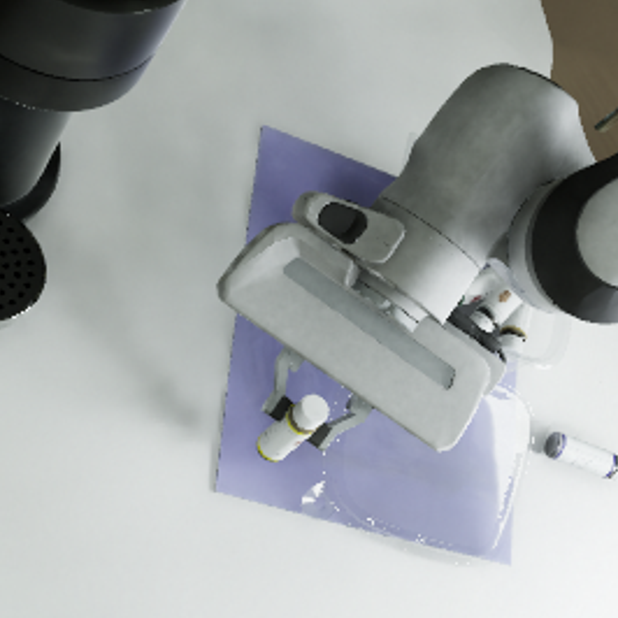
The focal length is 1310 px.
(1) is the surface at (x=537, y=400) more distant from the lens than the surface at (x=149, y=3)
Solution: Yep.
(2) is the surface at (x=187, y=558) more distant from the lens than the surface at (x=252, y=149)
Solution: Nope.
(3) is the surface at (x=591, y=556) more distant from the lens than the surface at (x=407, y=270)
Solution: Yep.
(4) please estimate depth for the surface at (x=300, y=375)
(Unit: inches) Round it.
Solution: About 40 inches.
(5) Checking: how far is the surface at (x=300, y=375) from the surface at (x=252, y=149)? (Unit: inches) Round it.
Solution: About 8 inches.
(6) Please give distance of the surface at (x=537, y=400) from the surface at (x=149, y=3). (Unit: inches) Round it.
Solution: About 21 inches.
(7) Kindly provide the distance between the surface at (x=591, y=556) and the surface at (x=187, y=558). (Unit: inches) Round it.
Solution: About 14 inches.
